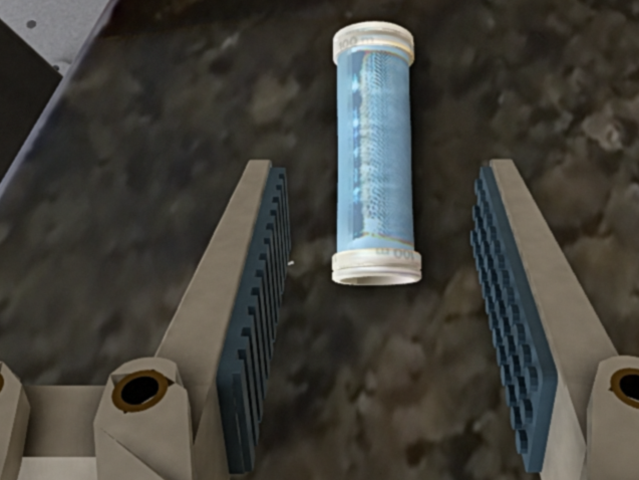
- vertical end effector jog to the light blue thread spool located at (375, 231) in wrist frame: 0.012 meters down
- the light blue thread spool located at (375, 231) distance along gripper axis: 0.008 meters
